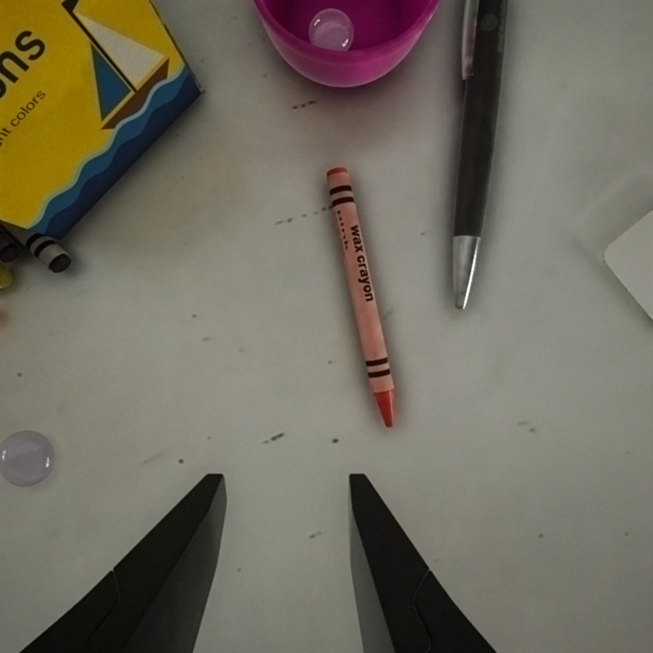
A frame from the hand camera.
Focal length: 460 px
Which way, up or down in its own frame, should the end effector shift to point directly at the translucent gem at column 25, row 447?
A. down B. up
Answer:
A
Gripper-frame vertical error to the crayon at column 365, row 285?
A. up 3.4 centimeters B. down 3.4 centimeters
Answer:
A
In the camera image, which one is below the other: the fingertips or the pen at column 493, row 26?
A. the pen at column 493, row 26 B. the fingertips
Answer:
B
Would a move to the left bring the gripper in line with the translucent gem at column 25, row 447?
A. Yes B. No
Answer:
A
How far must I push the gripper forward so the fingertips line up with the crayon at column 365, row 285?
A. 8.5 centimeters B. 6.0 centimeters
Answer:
B
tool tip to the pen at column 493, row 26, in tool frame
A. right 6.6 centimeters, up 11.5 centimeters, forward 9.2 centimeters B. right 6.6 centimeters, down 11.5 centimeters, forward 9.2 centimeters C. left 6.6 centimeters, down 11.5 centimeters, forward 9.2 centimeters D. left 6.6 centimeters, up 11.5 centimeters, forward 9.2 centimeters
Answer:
A
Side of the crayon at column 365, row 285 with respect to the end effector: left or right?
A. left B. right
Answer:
B
